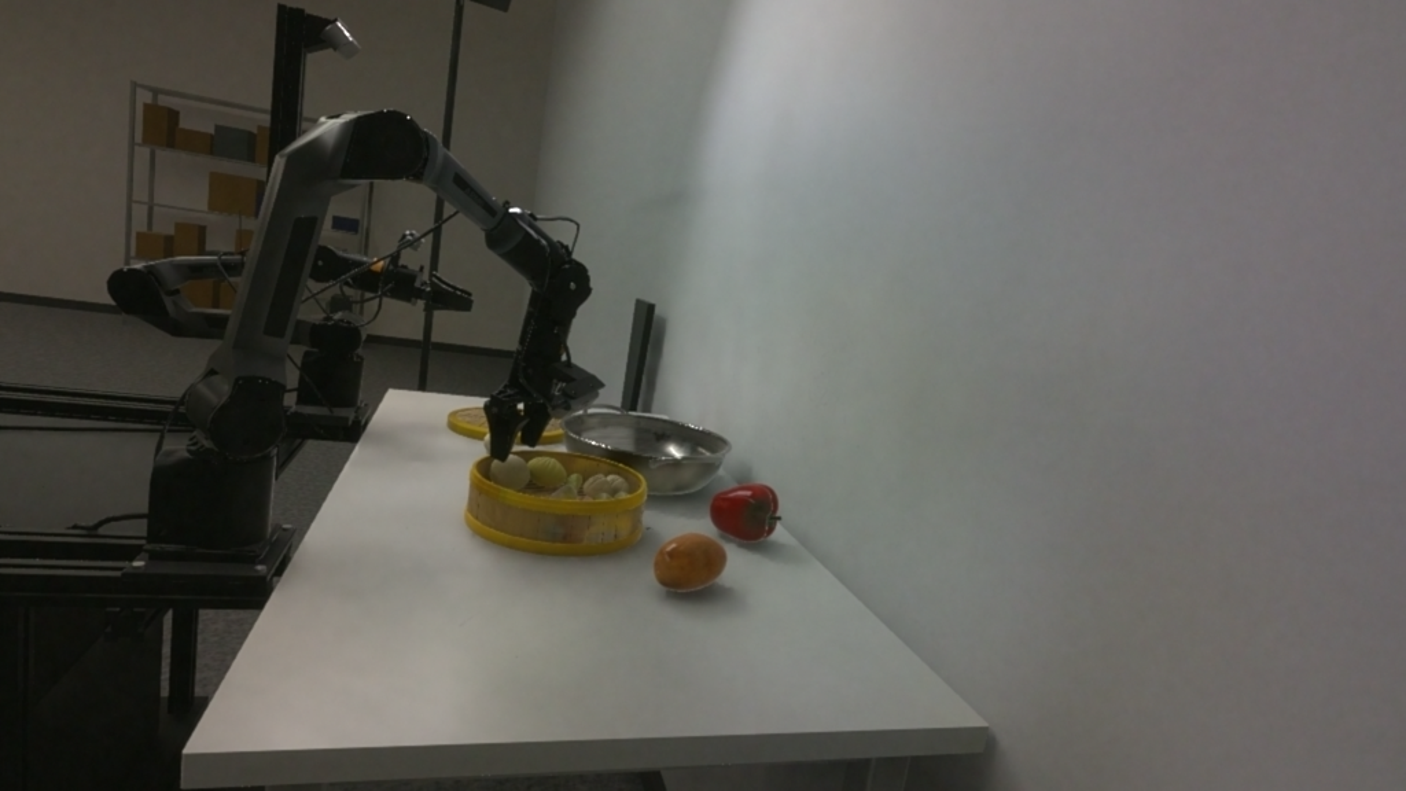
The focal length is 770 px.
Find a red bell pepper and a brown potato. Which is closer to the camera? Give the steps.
Red bell pepper: at (754, 522), depth ≈ 98.4 cm
Brown potato: at (691, 549), depth ≈ 81.1 cm
Depths: 81.1 < 98.4
Closer to the camera: brown potato
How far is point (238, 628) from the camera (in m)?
1.998
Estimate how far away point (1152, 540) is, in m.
0.534
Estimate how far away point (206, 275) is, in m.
1.171
